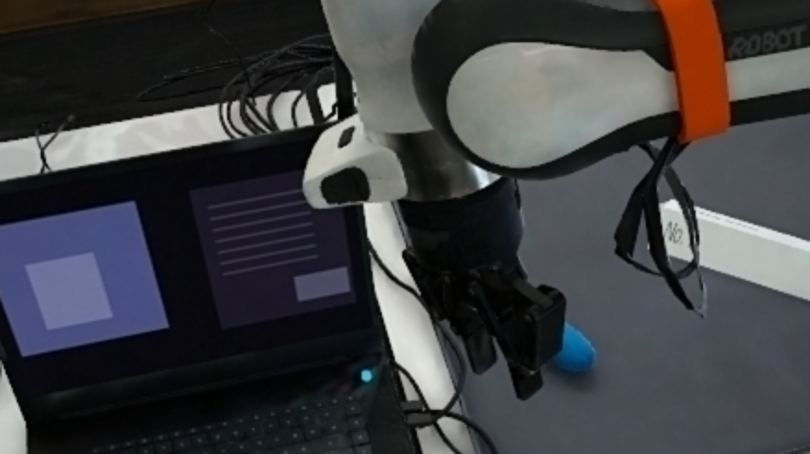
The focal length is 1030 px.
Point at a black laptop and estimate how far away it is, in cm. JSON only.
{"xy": [168, 373], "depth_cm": 112.1}
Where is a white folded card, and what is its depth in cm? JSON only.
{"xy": [750, 242], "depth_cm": 126.7}
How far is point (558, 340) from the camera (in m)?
0.67
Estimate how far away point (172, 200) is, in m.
1.01
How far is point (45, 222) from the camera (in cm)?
99.8
